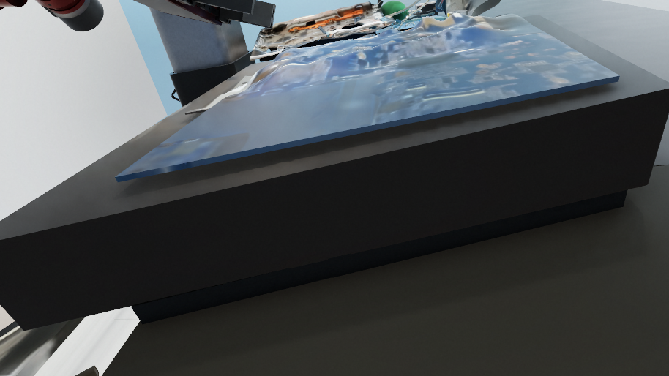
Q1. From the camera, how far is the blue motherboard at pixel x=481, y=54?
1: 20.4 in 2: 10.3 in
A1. 2

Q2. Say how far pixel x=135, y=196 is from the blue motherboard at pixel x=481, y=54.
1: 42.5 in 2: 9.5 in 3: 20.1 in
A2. 2

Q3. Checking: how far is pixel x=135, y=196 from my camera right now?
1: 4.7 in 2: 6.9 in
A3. 2

